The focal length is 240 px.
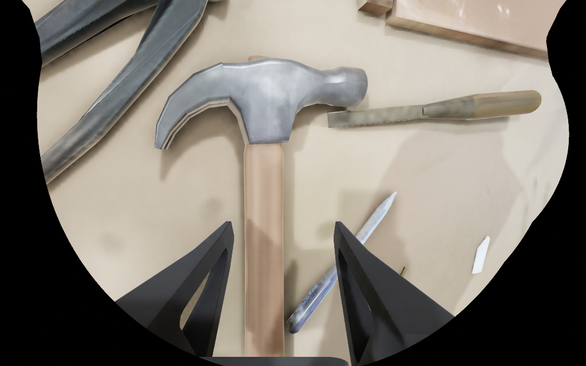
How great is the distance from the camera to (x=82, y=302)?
13 millimetres

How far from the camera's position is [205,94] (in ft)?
0.42

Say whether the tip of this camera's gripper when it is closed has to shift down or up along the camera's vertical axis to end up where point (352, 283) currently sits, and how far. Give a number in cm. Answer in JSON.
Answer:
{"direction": "down", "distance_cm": 2.3}

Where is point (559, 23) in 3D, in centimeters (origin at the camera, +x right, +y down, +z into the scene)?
(1.2, -0.7, 1.1)

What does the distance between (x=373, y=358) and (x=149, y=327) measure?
0.228ft

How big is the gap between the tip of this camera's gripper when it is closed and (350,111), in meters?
0.11

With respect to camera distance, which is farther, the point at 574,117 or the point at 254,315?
the point at 254,315

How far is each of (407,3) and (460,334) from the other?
23.5cm

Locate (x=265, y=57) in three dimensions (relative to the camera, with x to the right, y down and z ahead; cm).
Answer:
(-1.6, -7.6, 14.2)

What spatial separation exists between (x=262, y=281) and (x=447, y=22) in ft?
0.83

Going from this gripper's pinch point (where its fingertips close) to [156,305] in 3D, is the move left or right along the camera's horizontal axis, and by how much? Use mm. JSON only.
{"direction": "left", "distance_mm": 34}

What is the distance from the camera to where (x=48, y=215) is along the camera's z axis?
0.01 meters

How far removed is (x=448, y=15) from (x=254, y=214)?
22.6 centimetres

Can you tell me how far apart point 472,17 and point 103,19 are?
27.3cm

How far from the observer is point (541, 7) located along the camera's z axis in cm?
23.2

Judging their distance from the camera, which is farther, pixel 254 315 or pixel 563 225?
pixel 254 315

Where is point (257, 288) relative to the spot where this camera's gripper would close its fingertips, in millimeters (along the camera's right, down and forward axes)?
(-18, 44, 22)

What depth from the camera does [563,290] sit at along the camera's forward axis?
1.2 centimetres

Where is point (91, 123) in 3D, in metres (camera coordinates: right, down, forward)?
(-0.108, -0.032, 0.126)

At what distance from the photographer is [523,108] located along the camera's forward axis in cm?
22.3

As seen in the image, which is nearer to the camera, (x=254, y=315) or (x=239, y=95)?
(x=239, y=95)

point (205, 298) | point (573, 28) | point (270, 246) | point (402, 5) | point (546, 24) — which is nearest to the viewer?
point (573, 28)

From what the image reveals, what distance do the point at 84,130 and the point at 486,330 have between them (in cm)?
17.0

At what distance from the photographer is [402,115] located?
195 mm

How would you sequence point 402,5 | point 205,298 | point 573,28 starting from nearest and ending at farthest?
1. point 573,28
2. point 205,298
3. point 402,5

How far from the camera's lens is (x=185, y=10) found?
0.429 ft

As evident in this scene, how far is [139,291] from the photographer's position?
0.243ft
